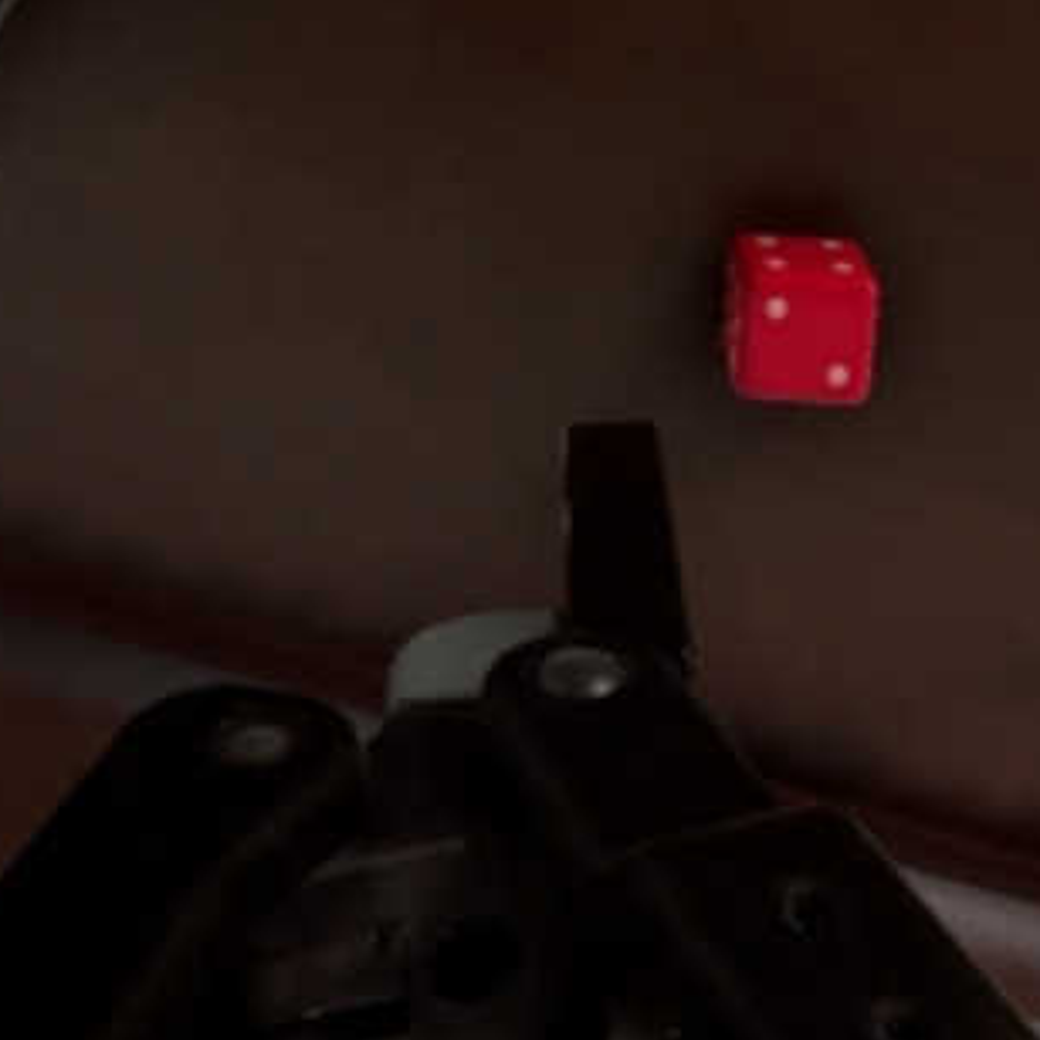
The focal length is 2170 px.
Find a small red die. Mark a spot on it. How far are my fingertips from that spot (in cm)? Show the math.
Where the fingertips would meet: pixel (934, 517), depth ~ 17.3 cm
Small red die: pixel (821, 330), depth ~ 22.8 cm
Ahead = object depth - fingertip depth = 22.8 - 17.3 = 5.5 cm
Right of the fingertips ~ -0.1 cm
Down from the fingertips ~ -1.7 cm
Straight-line distance = sqrt(ahead**2 + right**2 + down**2) = sqrt(5.5**2 + (-0.1)**2 + (-1.7)**2) = 5.8 cm
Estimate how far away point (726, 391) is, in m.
0.25
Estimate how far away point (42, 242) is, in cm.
23.9
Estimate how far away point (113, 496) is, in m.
0.25
